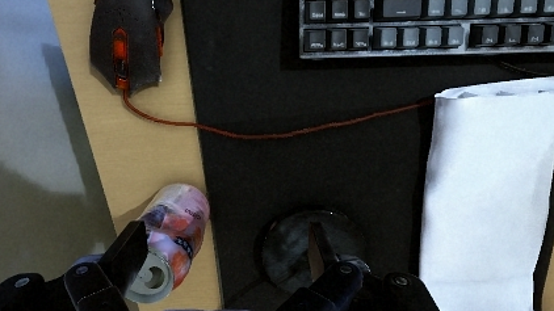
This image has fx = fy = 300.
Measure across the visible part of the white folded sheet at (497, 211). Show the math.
True size ~ 14.0 cm
Edges: (422, 202), (547, 217)
Apparent size = sqrt((547 - 422)**2 + (217 - 202)**2) = 126 px
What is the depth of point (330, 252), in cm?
12.9
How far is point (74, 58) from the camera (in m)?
0.315
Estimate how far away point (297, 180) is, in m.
0.342
